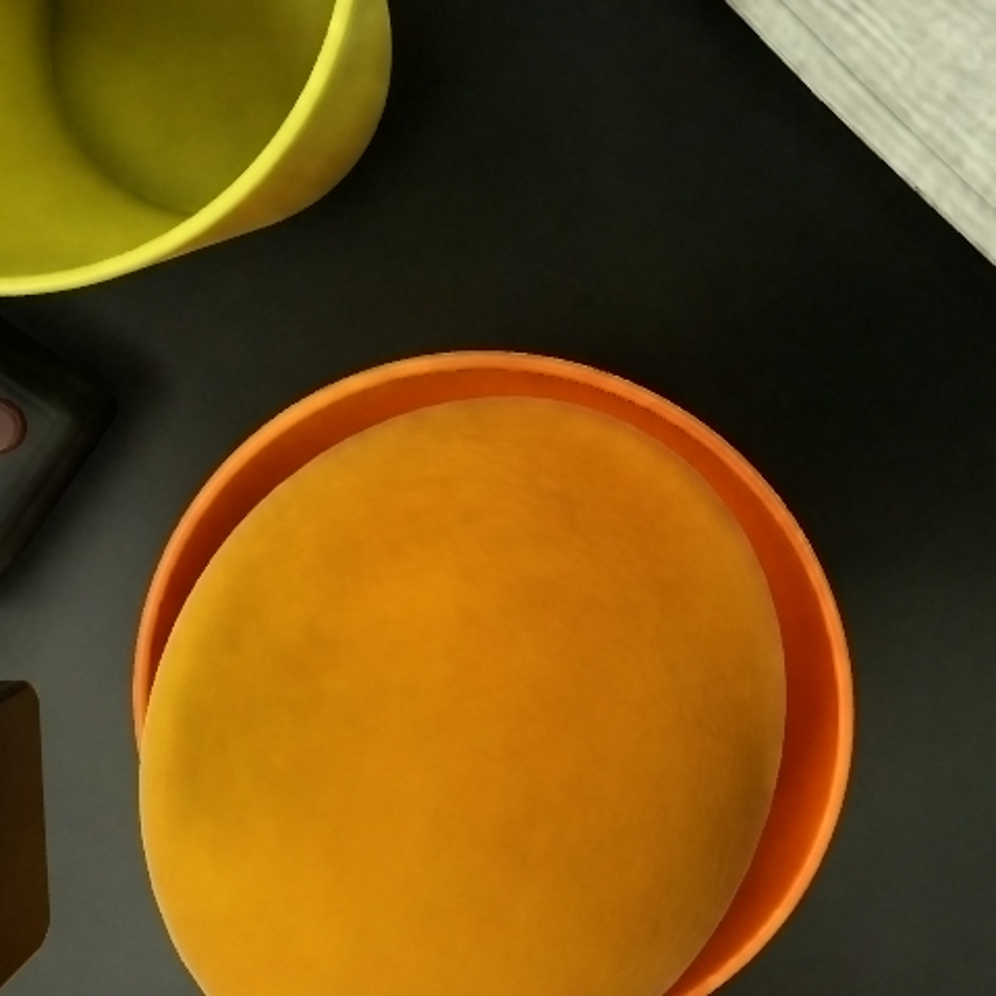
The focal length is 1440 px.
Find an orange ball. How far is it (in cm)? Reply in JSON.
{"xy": [391, 658], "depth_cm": 12.0}
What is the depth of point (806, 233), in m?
0.230
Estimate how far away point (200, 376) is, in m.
0.233
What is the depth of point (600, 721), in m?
0.123
